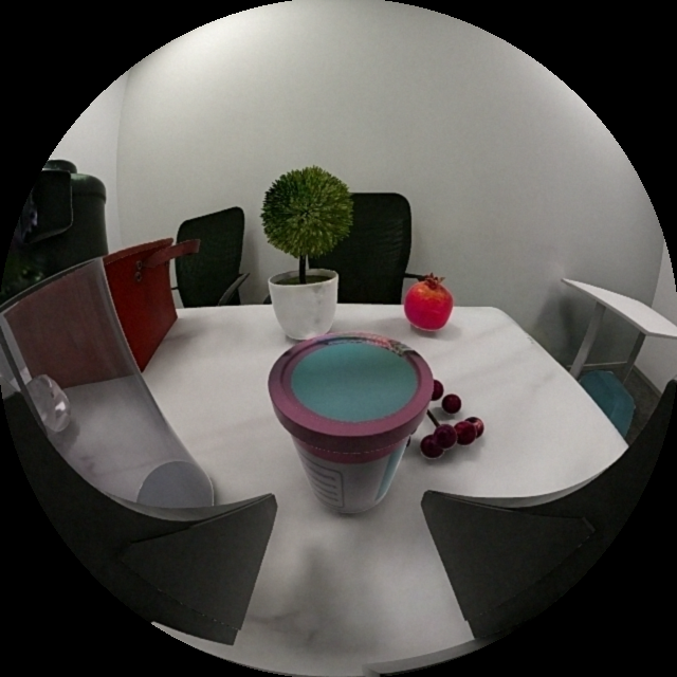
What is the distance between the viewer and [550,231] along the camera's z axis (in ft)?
2.761

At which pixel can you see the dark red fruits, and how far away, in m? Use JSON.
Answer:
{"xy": [442, 438], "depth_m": 0.141}

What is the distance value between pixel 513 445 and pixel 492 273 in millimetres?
1183

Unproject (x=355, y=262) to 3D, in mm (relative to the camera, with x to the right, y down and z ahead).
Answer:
(72, -312, 936)

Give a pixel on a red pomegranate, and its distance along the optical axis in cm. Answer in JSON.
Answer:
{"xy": [422, 311], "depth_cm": 31.0}

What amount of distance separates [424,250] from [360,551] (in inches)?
45.42

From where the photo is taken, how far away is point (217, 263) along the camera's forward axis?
1007 mm

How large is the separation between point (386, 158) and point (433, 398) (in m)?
1.095

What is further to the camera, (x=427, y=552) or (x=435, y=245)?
(x=435, y=245)

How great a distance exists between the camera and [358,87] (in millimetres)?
648

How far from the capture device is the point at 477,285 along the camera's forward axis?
3.514 feet

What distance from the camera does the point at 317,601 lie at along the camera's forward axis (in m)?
0.069

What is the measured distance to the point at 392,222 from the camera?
89.9 cm

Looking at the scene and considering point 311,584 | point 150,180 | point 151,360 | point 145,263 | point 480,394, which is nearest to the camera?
point 311,584

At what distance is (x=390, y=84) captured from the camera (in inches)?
24.39

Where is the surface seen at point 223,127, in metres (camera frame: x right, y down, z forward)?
(-0.600, -1.103, 0.770)

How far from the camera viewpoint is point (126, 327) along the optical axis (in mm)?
225

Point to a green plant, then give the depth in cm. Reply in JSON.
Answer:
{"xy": [309, 292], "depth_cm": 27.6}

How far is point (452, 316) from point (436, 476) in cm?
31.5

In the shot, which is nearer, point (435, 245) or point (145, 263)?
point (145, 263)
